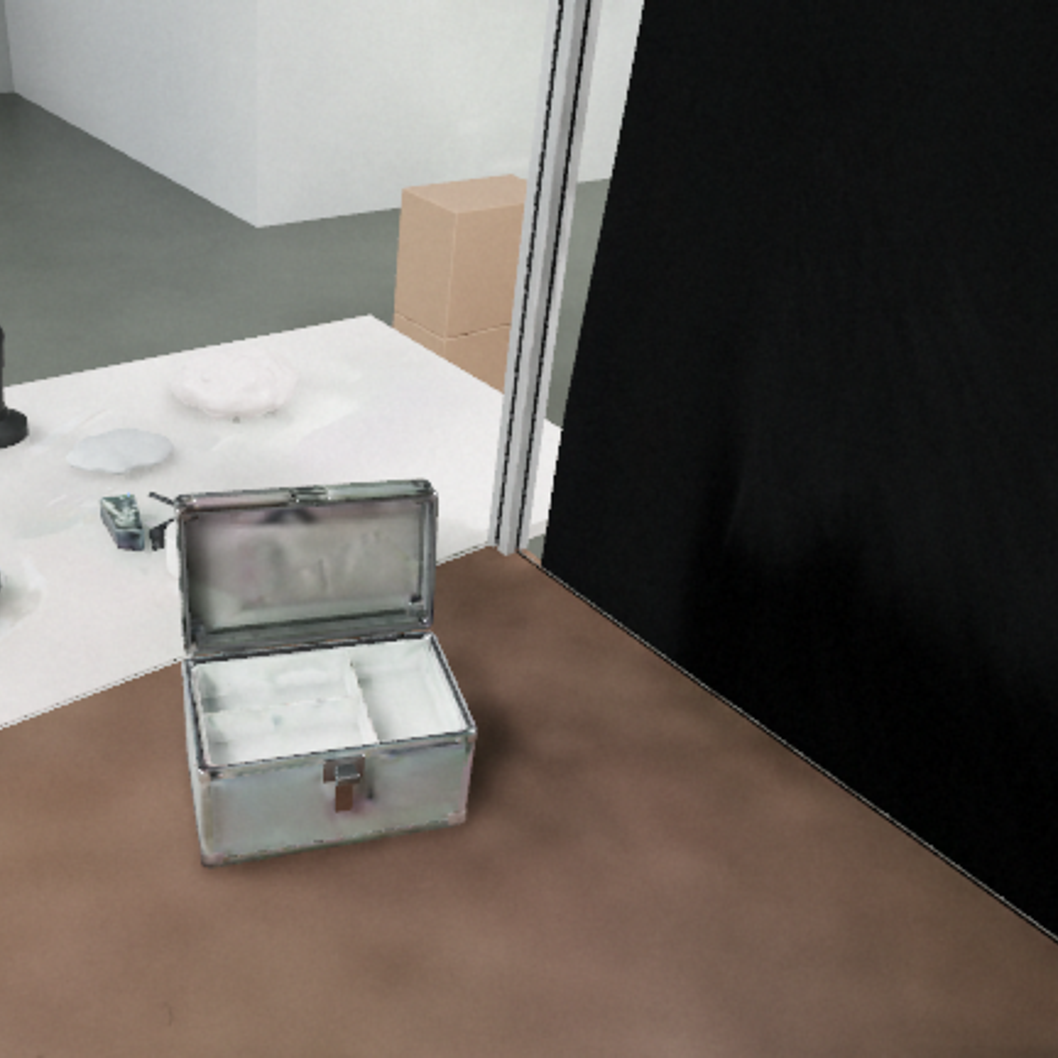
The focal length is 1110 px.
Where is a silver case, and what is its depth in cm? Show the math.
Pixel: (385, 535)
Edge pixels: (296, 487), (345, 844)
Apparent span = sqrt((345 - 296)^2 + (844 - 487)^2) = 360 px
True span: about 33.1 cm
Depth = focal length * true span / apparent span = 1110 * 33.1 / 360 = 102.1 cm
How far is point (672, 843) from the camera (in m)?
1.074
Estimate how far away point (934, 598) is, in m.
1.033
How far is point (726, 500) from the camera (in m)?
1.205
